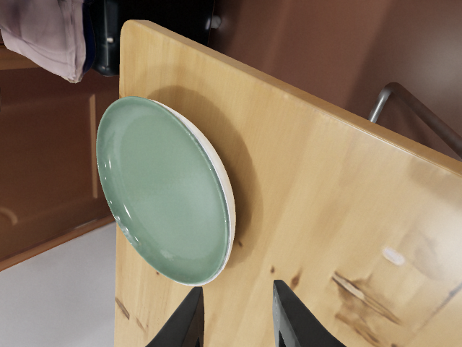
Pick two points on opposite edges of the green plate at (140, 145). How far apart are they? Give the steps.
Physical size ≈ 18.0 cm
Edge pixels: (117, 99), (208, 280)
Size in pixels = √((208 − 117)² + (280 − 99)²) = 203 px
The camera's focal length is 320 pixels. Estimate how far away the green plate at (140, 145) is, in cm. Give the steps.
Depth = focal length × physical size / size in pixels = 320 × 18.0 / 203 = 28.4 cm
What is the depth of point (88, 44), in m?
0.799
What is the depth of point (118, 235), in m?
0.463
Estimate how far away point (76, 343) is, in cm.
123.0
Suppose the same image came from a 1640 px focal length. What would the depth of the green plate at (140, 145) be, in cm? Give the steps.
Depth = focal length × physical size / size in pixels = 1640 × 18.0 / 203 = 145.4 cm
